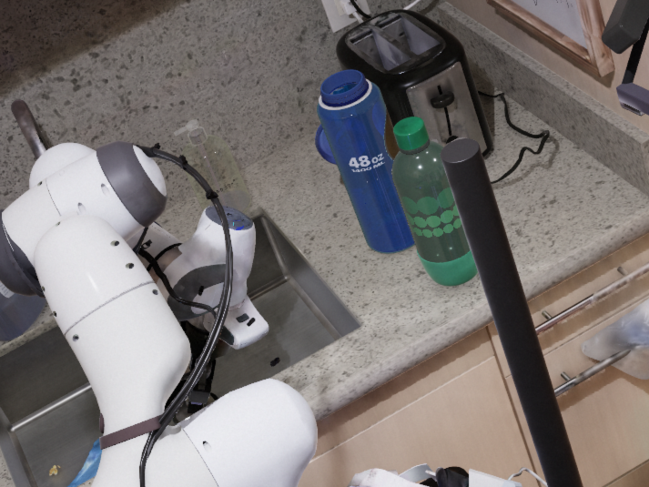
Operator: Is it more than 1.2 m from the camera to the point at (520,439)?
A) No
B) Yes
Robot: B
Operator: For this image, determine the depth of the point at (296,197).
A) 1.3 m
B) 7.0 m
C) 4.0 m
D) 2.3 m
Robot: D
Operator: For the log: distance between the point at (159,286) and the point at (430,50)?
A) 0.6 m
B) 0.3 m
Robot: A
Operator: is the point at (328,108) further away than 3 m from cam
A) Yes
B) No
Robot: B
